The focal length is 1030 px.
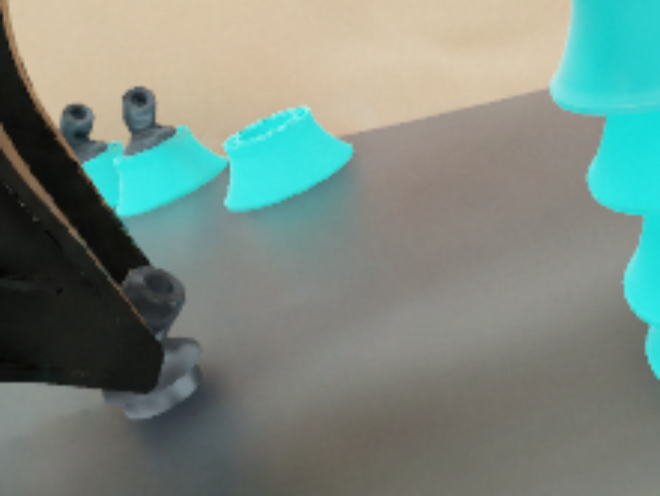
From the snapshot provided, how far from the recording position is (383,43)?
0.482 metres

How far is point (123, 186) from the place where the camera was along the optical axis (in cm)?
54.3

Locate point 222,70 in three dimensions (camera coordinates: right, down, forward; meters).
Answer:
(-0.057, -0.096, 0.554)

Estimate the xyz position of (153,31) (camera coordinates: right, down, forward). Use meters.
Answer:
(-0.096, -0.119, 0.570)

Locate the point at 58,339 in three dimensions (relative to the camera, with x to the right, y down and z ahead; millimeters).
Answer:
(-65, 21, 261)

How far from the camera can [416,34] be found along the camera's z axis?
46.8 centimetres

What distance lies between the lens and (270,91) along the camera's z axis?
21.30 inches

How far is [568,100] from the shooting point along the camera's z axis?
18.1 centimetres

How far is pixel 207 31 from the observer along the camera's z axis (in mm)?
546

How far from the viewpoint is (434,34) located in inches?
18.21

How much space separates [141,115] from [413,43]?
0.480ft

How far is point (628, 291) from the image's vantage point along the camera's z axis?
0.206 metres

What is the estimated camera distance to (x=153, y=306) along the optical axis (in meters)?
0.290
